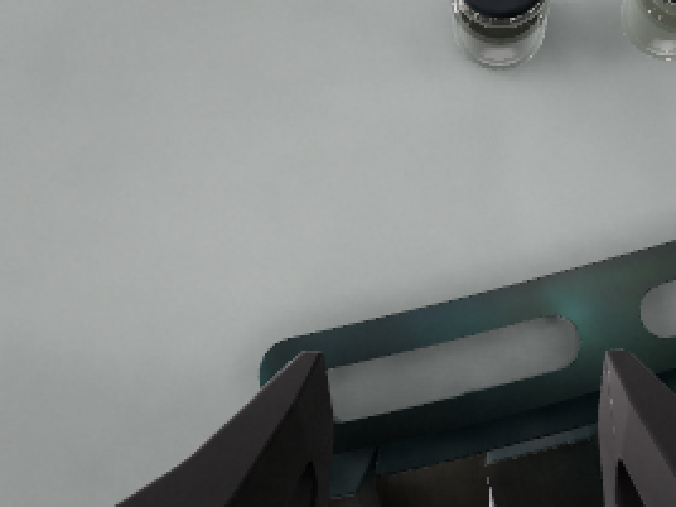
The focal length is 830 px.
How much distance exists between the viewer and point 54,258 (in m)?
0.200

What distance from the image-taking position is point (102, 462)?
0.194m

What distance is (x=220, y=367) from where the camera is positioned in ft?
0.624

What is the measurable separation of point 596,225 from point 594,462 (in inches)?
2.52

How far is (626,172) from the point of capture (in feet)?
0.581

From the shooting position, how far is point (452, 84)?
0.609 feet

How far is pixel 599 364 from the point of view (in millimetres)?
167

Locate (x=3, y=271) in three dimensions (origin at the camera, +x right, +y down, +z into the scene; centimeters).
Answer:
(-8.6, 0.7, 20.2)

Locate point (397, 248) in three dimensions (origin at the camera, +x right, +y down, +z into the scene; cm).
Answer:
(1.3, -0.1, 18.5)

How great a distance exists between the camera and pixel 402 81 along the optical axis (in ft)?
0.616

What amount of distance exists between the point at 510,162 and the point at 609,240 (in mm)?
28

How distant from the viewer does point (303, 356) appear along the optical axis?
0.350 feet

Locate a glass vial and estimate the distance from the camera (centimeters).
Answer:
(488,34), 16.4 centimeters
